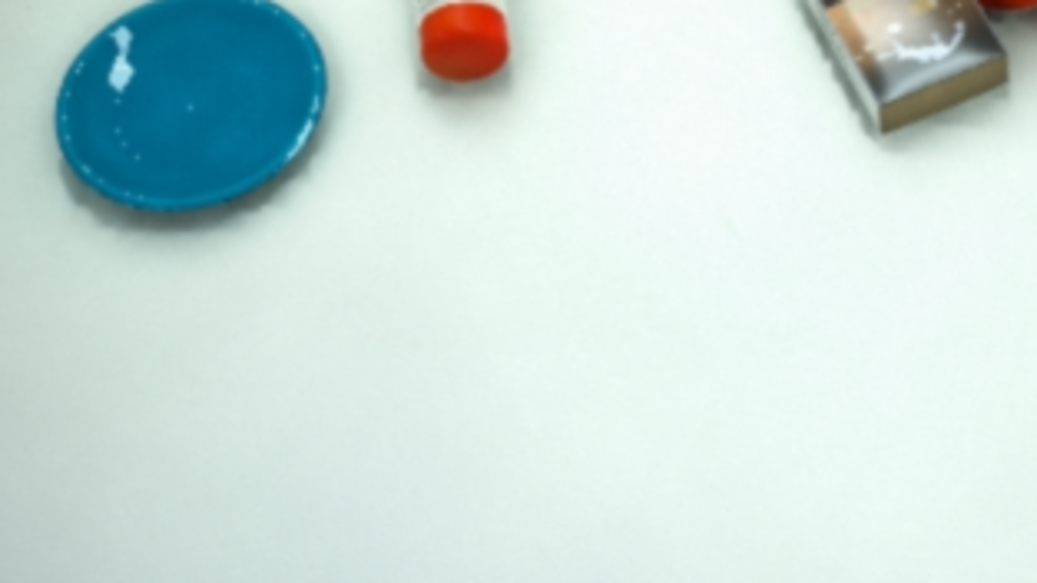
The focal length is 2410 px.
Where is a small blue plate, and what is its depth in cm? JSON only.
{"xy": [170, 110], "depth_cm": 88.8}
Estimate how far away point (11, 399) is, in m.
0.834
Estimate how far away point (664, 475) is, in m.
0.790
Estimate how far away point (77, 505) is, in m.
0.808
